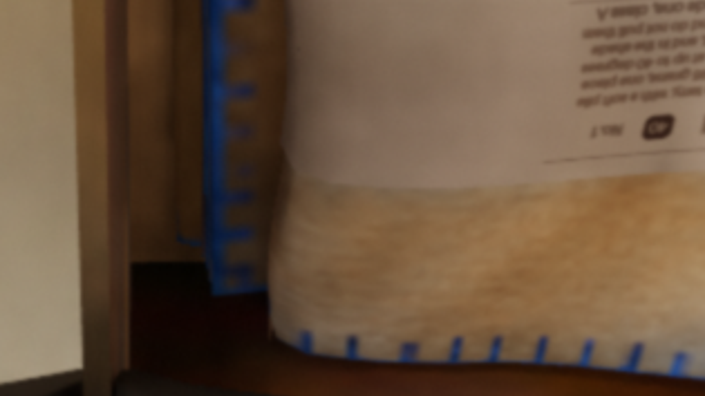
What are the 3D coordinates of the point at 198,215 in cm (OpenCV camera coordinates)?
(-3.4, 0.4, 35.2)

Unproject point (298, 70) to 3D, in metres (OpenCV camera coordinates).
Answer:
(-0.010, -0.023, 0.286)

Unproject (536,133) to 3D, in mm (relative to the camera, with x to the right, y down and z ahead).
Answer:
(33, -12, 294)

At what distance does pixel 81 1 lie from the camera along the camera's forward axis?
0.401 feet

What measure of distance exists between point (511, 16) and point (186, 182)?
9.7 cm

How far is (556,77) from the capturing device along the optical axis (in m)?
0.288

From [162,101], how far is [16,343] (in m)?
0.077

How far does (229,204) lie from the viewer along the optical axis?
32.8cm

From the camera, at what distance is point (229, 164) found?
323 mm

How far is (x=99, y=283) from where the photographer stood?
137 mm

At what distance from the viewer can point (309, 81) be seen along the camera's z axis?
0.938 feet

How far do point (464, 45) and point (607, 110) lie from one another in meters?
0.032

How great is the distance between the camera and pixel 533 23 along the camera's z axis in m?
0.280

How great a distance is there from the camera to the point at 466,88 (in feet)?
0.936

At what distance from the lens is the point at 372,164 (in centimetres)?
29.3
